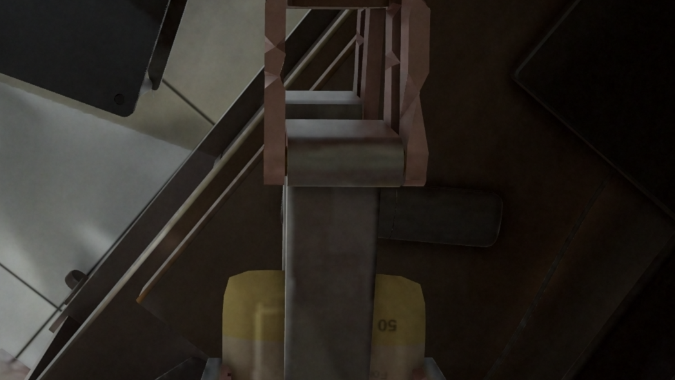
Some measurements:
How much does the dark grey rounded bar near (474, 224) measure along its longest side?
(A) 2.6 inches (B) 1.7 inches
(A)

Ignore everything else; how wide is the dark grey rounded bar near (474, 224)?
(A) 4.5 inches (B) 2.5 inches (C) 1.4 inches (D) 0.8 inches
(C)

